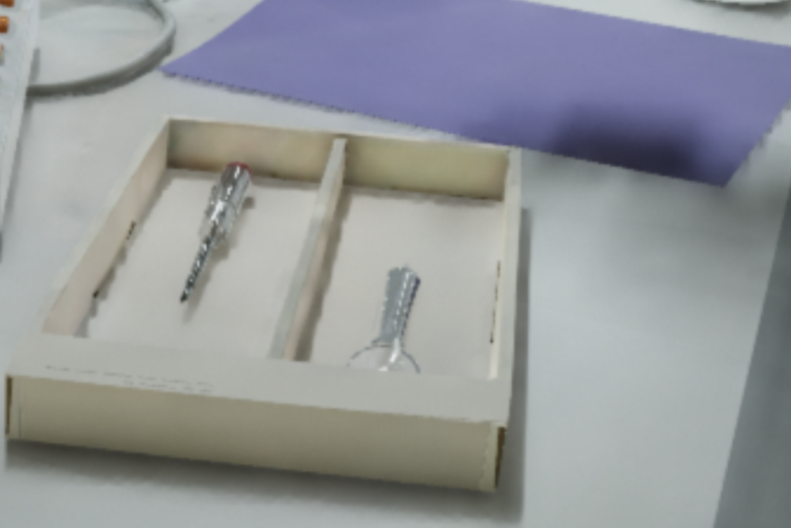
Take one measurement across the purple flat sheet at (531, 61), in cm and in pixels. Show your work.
Real span ≈ 32.3 cm
Opposite edges: (258, 3), (778, 114)
Span in pixels = √((778 - 258)² + (114 - 3)²) = 532 px
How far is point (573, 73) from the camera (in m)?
1.168
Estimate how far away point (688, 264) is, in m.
0.921
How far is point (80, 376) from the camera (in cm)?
72.2
